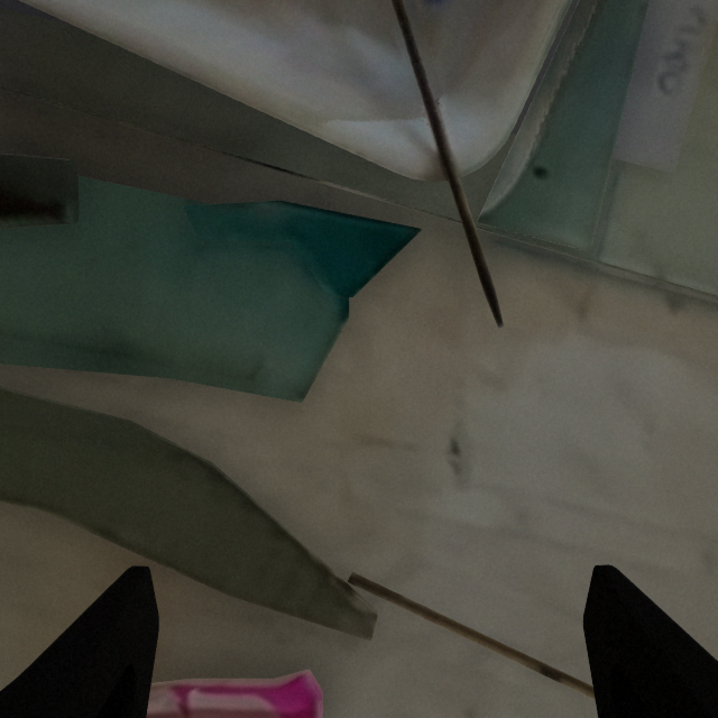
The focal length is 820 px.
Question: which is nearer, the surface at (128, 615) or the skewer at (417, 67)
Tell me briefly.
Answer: The surface at (128, 615).

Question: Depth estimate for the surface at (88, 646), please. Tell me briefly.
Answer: Roughly 10.6 cm from the viewpoint.

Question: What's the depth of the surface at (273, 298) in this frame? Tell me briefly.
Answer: The surface at (273, 298) sits about 22.3 cm away.

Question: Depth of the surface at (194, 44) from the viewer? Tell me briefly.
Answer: Roughly 19.9 cm.

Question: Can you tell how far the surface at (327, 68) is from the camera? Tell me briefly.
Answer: 21.0 cm or so.

